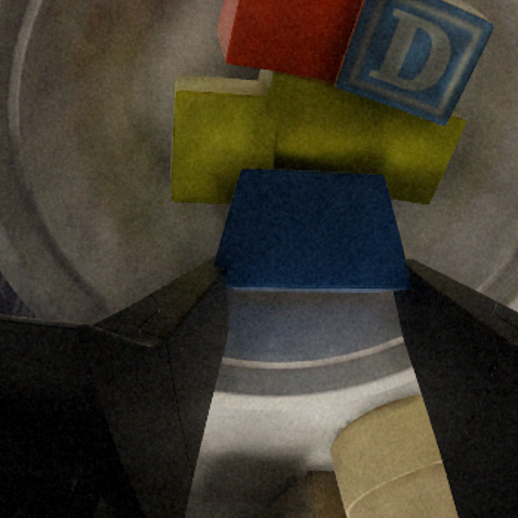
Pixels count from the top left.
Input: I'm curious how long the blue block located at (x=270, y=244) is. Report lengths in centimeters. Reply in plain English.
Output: around 4.2 cm
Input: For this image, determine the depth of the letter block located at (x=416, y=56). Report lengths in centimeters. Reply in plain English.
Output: The camera is 8.5 cm from the letter block located at (x=416, y=56).
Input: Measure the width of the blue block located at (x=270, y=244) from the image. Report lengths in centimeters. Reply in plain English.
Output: About 2.9 cm across.
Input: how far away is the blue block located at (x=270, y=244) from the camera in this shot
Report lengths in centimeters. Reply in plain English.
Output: 9.7 cm or so.
